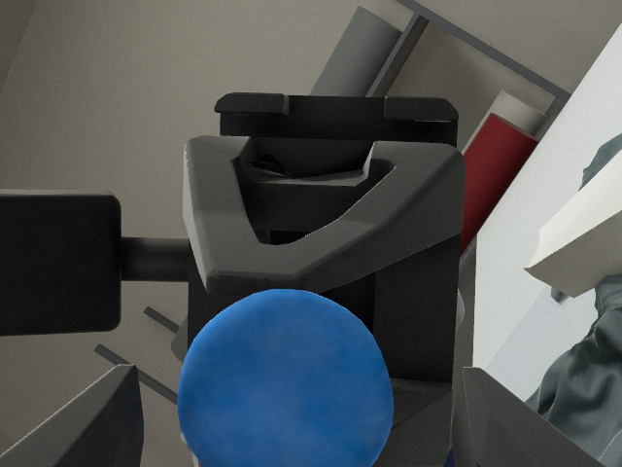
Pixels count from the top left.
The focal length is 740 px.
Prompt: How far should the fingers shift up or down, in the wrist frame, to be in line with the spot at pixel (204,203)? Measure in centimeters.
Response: Looks like 1 cm up.

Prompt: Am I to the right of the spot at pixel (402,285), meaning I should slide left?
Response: no

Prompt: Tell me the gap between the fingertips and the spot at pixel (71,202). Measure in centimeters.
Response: My estimate: 13 cm.

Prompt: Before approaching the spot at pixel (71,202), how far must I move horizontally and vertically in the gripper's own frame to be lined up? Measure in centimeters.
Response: The sideways and vertical offset from the gripper's axis to the spot at pixel (71,202) is 7 cm to the left and 2 cm down.

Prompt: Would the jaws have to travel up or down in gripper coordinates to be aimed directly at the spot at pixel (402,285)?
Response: For pointing at the spot at pixel (402,285), the required vertical shift in the tool frame is down.

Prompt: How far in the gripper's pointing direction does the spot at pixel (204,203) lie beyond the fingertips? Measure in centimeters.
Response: Approx. 4 cm.

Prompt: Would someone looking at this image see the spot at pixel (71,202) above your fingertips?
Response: Yes.

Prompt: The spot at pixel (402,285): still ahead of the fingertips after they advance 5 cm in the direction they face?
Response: yes

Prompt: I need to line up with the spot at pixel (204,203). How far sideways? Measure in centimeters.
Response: Roughly 2 cm to the left for the spot at pixel (204,203).

